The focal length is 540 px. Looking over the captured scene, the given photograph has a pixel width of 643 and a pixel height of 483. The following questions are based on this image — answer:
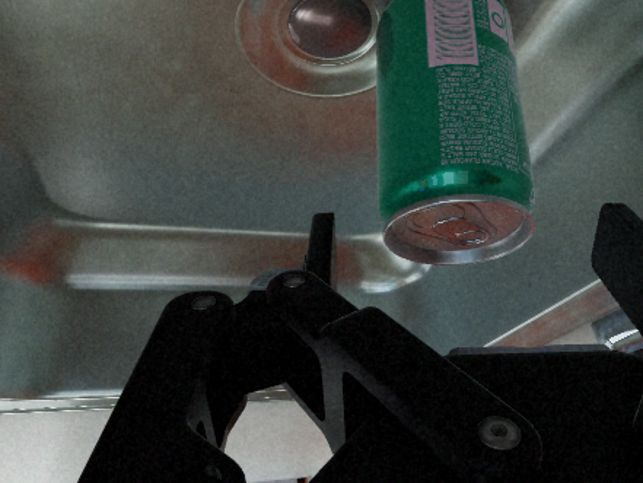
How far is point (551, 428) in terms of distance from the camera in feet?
0.261

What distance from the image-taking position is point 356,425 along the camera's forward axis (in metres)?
0.103

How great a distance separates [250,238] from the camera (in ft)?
1.311

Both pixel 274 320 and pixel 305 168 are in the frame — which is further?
pixel 305 168

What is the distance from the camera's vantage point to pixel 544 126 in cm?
26.4

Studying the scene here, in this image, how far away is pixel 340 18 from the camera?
0.777ft

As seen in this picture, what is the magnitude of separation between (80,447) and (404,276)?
372 millimetres

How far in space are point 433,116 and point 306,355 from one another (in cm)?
10.1

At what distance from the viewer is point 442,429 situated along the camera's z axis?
0.242 feet

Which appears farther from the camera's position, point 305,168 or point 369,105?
point 305,168

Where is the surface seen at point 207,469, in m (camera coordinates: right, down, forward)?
(-0.016, 0.032, 0.078)

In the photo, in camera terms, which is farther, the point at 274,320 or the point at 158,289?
the point at 158,289

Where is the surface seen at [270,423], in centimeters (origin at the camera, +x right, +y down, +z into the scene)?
(-4.8, 17.6, 52.9)

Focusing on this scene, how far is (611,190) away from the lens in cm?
22.8

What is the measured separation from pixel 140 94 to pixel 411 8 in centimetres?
13.5

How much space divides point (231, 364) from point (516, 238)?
127 millimetres

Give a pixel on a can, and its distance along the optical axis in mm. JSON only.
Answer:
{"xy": [423, 38], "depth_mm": 198}

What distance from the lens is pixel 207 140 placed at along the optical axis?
0.992ft
